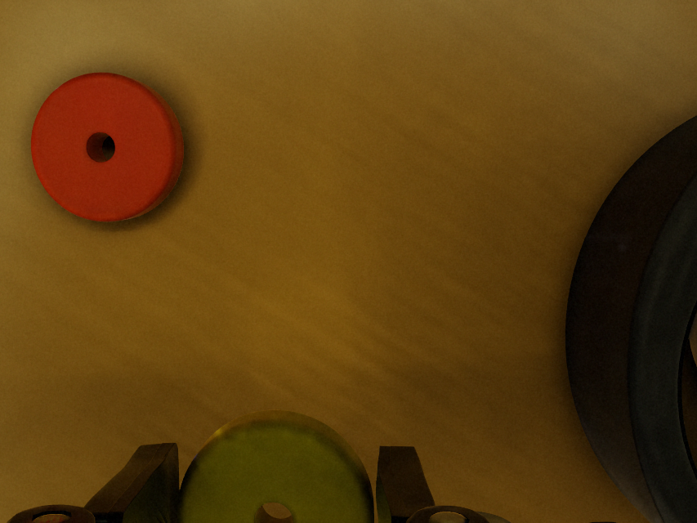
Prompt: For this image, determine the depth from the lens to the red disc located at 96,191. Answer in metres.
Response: 0.193

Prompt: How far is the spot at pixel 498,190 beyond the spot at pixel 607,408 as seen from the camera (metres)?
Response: 0.028

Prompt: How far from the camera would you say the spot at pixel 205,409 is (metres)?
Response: 0.206

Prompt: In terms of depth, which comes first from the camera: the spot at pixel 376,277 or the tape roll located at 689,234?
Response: tape roll located at 689,234

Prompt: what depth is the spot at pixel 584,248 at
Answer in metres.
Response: 0.198

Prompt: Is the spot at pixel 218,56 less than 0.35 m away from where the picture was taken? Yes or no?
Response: yes

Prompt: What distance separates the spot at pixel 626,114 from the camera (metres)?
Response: 0.199

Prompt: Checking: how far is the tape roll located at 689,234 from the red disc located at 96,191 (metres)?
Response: 0.136

